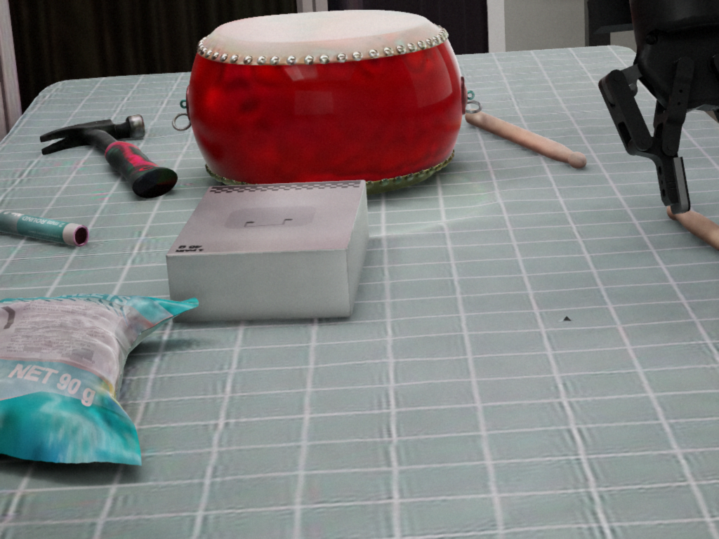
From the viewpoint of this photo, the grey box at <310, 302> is 3.4 feet away.
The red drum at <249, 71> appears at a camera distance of 4.2 feet.
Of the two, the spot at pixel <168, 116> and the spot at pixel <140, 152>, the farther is the spot at pixel <168, 116>.
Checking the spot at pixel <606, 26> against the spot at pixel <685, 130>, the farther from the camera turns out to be the spot at pixel <685, 130>.
